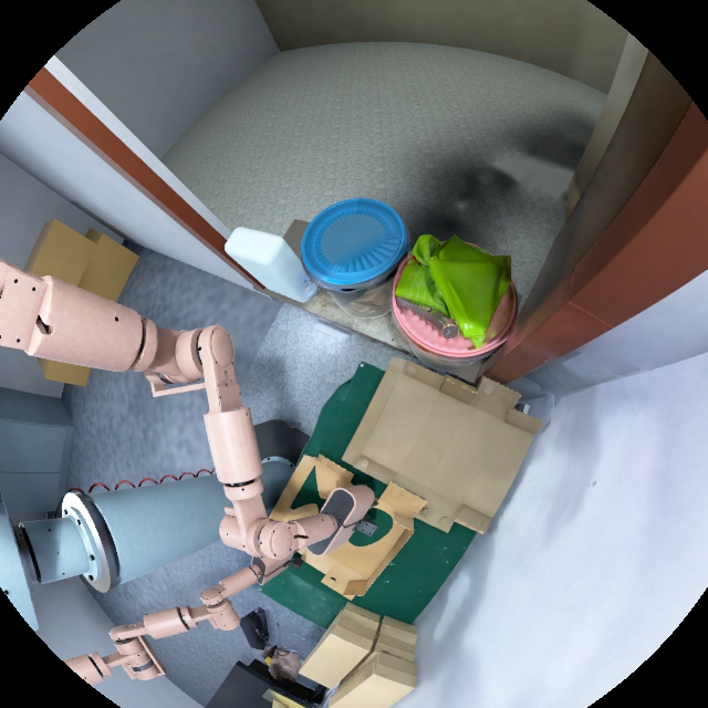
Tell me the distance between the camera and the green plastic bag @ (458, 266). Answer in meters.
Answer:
0.587 meters
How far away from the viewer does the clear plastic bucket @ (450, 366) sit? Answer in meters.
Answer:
0.741 meters
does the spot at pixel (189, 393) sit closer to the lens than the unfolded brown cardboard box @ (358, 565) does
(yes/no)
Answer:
no
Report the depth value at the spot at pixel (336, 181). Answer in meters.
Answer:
1.117 meters
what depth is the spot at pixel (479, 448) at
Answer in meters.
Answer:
0.677 meters
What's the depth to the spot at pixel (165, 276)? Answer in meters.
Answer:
1.465 meters
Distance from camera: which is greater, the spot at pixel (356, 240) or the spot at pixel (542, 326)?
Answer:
the spot at pixel (356, 240)
